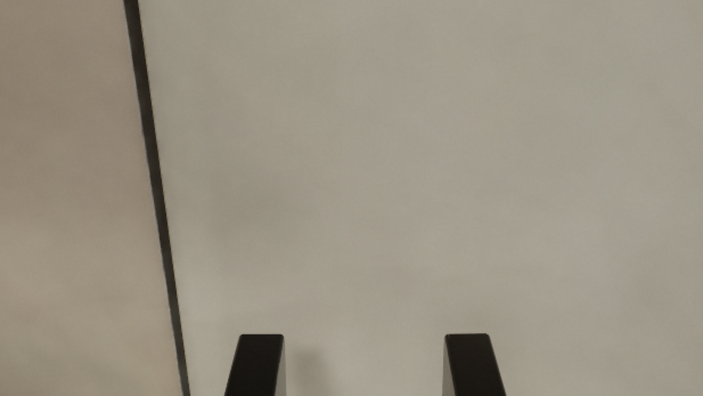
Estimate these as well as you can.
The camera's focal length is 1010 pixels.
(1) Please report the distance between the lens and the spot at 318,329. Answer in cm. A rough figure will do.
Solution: approx. 21 centimetres
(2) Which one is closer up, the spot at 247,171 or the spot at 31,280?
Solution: the spot at 247,171
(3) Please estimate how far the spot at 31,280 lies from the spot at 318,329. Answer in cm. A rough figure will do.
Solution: approx. 7 centimetres
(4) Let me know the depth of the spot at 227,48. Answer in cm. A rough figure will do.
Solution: approx. 17 centimetres
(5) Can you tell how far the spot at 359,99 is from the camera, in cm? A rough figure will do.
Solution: approx. 17 centimetres
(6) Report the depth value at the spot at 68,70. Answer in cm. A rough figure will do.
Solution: approx. 19 centimetres
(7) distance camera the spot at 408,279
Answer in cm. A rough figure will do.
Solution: approx. 19 centimetres
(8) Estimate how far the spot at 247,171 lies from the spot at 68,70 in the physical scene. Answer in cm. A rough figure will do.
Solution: approx. 4 centimetres
